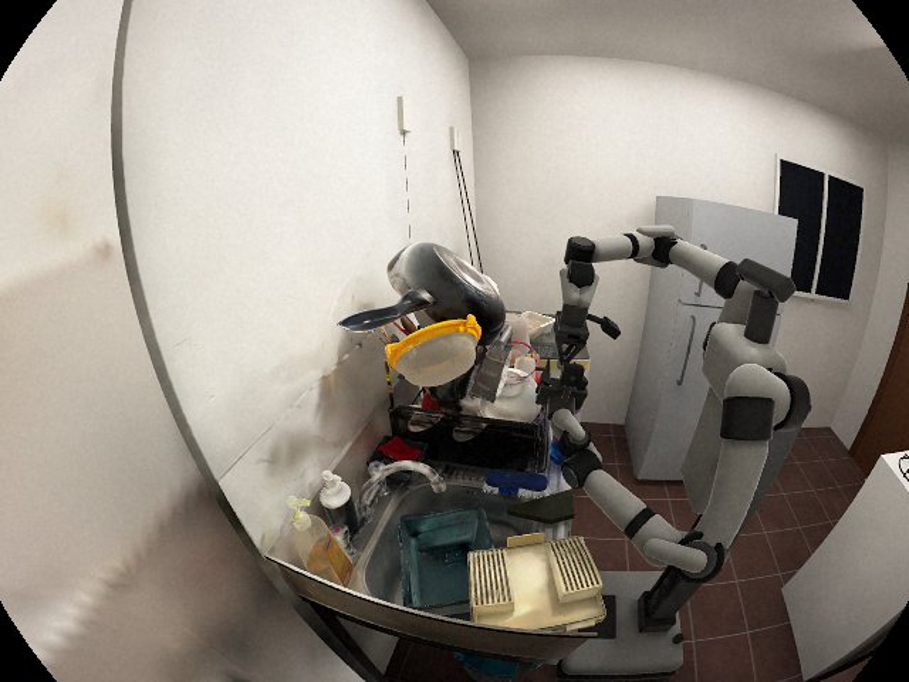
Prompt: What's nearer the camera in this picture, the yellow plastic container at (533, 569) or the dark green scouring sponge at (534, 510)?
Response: yellow plastic container

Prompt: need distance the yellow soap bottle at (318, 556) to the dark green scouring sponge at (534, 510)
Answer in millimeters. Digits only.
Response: 492

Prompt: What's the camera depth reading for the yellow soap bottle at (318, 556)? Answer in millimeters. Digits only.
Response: 520

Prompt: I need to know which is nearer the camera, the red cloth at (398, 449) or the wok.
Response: wok

